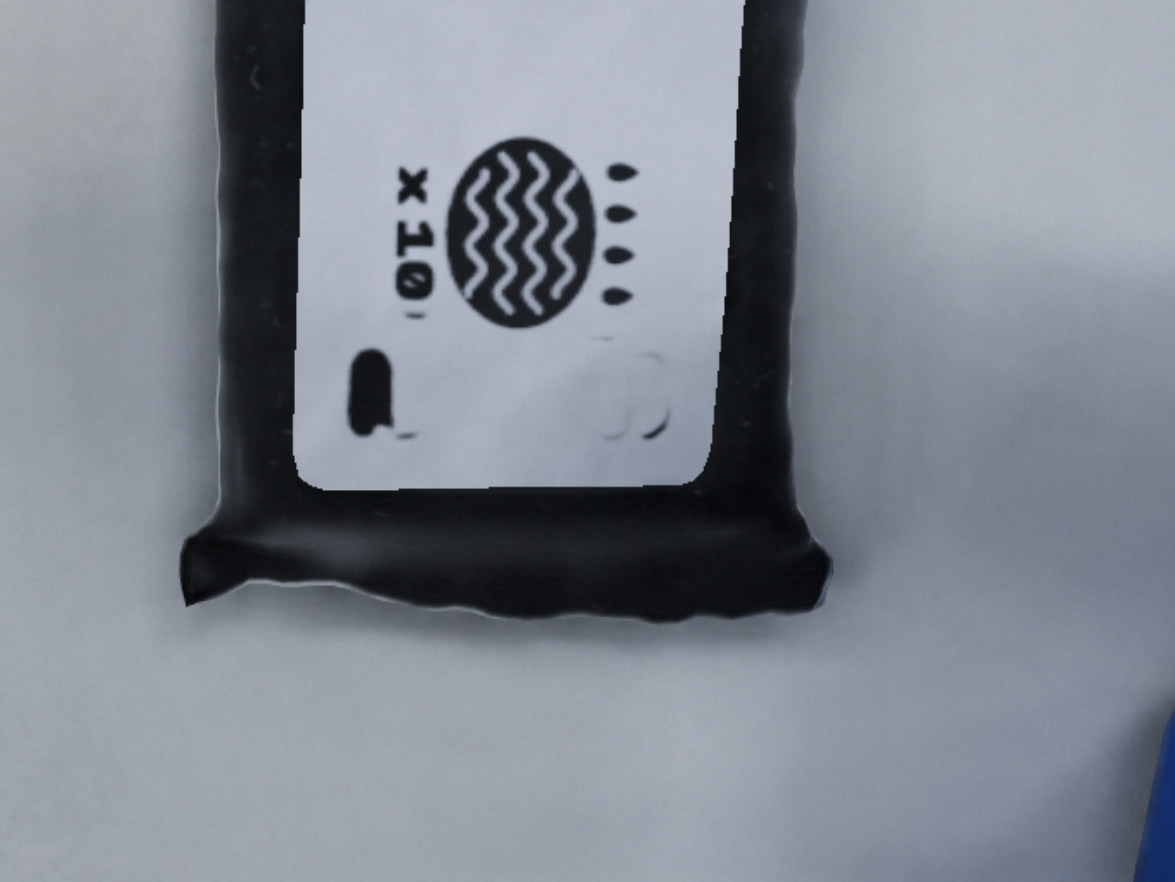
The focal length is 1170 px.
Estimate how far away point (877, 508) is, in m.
0.181
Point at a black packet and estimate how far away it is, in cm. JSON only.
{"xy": [610, 375], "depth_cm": 14.9}
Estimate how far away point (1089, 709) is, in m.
0.182
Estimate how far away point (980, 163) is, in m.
0.179
